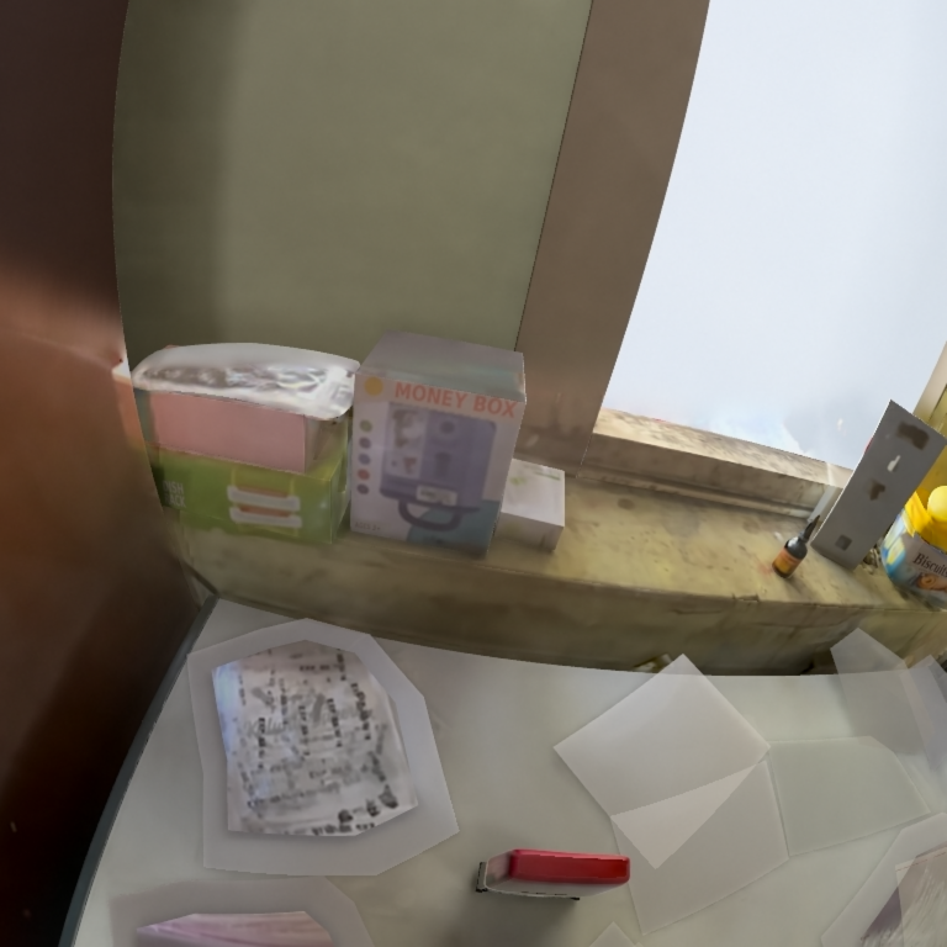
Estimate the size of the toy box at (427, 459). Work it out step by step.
True size ≈ 18.6 cm
Edges: (412, 542), (449, 339)
Size in pixels = √((449 − 412)² + (542 − 339)²) = 206 px
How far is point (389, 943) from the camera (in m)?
0.203
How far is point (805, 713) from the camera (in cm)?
39.1
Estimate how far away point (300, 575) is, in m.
0.457
